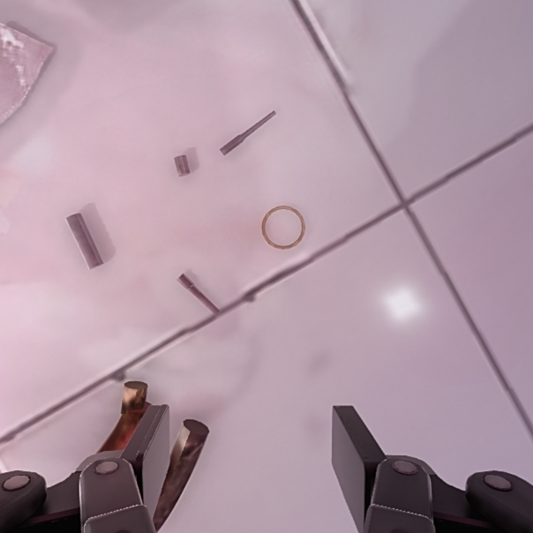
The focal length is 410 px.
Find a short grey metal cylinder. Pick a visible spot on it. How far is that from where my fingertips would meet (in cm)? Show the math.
Where the fingertips would meet: pixel (249, 428), depth ≈ 14.5 cm
Short grey metal cylinder: pixel (77, 228), depth ≈ 23.4 cm
Forward = object depth - fingertip depth = 23.4 - 14.5 = 8.9 cm
Right of the fingertips ≈ -9.7 cm
Down from the fingertips ≈ -7.7 cm
Straight-line distance = sqrt(forward^2 + right^2 + down^2) = sqrt(8.9^2 + (-9.7)^2 + (-7.7)^2) = 15.3 cm
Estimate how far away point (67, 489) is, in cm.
9.7
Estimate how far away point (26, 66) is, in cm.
23.4
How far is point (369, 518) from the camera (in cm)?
7.4
